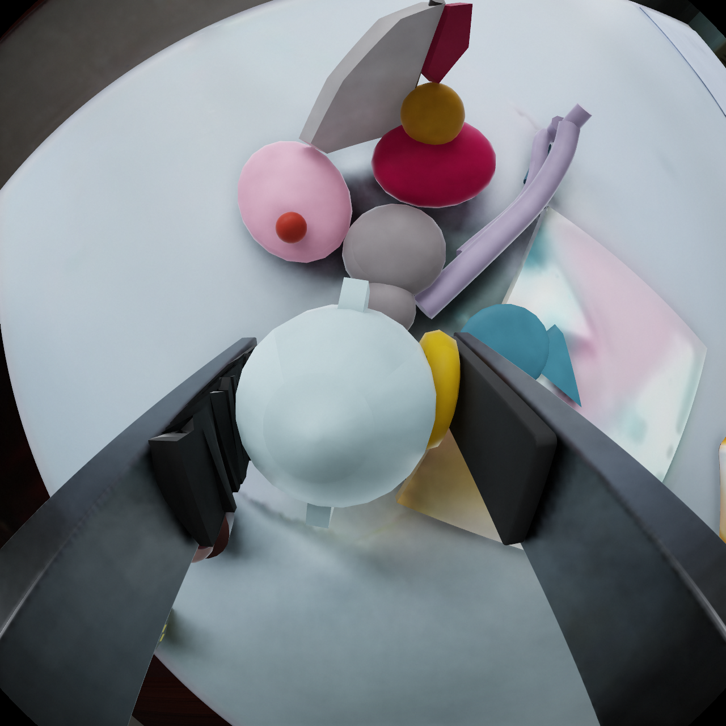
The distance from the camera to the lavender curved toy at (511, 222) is 10.5 centimetres.
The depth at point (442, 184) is 9.9 centimetres.
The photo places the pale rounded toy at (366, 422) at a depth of 3.4 centimetres.
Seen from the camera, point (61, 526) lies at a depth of 1.9 centimetres.
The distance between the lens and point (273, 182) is 10.0 centimetres.
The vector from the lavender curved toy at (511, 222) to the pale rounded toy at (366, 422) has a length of 10.5 centimetres.
